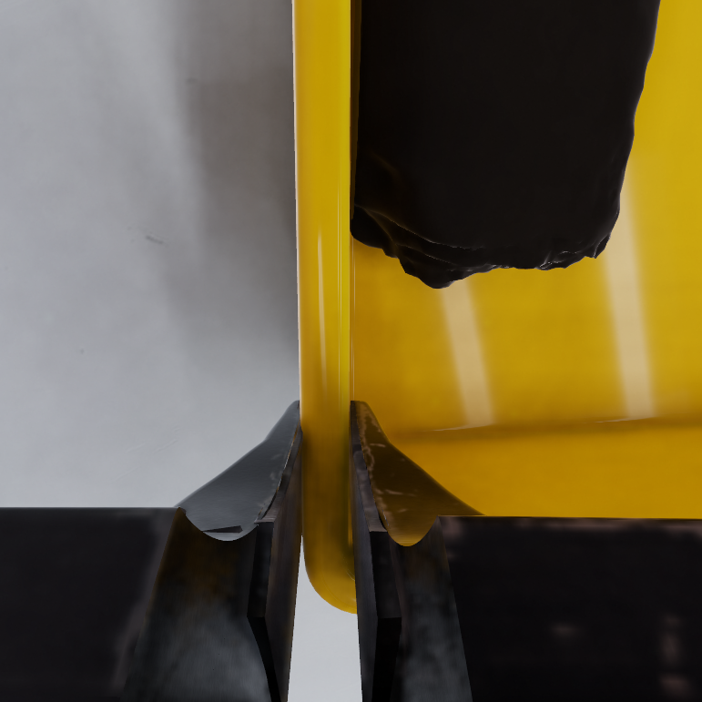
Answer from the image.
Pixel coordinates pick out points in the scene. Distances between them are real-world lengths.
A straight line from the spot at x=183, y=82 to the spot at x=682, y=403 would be 22.0 cm long.
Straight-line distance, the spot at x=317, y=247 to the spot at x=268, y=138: 9.2 cm.
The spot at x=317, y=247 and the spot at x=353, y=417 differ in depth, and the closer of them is the spot at x=317, y=247.
